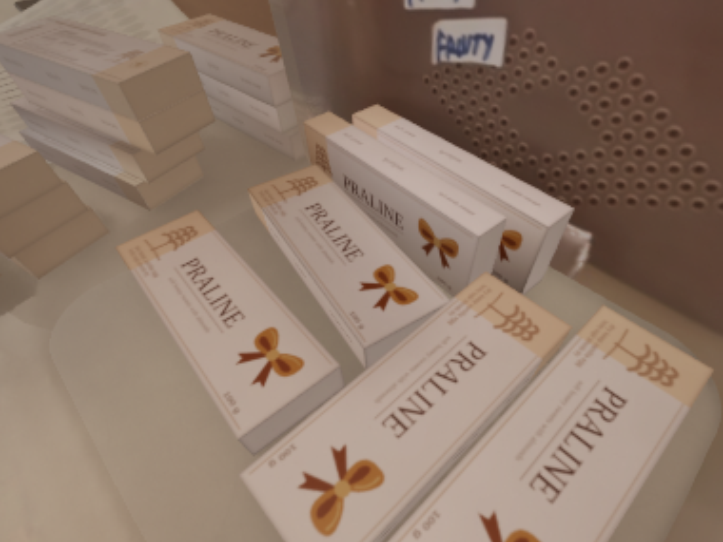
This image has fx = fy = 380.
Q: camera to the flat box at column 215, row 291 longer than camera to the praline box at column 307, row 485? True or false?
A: True
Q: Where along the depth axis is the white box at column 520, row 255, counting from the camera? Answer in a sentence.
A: The camera sees the white box at column 520, row 255 at a depth of 0.202 m.
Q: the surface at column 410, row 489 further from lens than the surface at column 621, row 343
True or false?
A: False
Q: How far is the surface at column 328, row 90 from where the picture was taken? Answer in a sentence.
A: The z-distance from the camera to the surface at column 328, row 90 is 0.300 m.
